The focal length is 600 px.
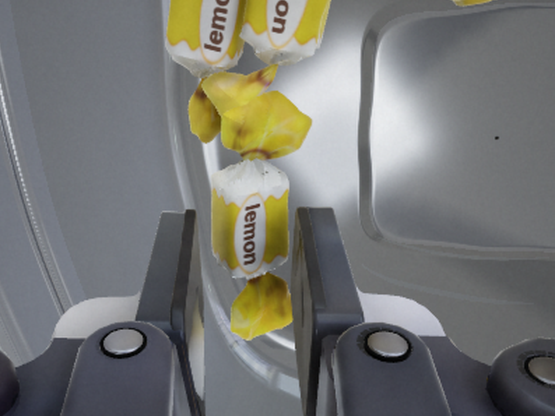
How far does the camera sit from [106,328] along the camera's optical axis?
0.249 feet

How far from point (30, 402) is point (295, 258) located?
5.8 cm

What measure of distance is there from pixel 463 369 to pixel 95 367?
47 millimetres

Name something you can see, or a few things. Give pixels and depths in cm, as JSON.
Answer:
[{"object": "sweet", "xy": [257, 247], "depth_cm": 11.9}]

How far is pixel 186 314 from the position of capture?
0.280 ft

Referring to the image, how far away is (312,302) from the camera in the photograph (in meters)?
0.087

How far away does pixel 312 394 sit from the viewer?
90 mm

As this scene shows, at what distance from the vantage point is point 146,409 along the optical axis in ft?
0.209

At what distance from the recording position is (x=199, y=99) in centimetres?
11.6

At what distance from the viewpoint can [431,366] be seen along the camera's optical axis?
73mm

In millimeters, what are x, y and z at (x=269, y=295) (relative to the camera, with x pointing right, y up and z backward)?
(-2, -19, -131)

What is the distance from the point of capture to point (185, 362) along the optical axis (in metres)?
0.084

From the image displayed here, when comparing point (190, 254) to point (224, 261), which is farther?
point (224, 261)

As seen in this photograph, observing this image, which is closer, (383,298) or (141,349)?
(141,349)

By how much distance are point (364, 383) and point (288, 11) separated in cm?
6.2

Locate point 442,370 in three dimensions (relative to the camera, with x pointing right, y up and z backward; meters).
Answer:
(0.021, -0.021, -0.079)

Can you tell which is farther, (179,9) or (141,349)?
(179,9)
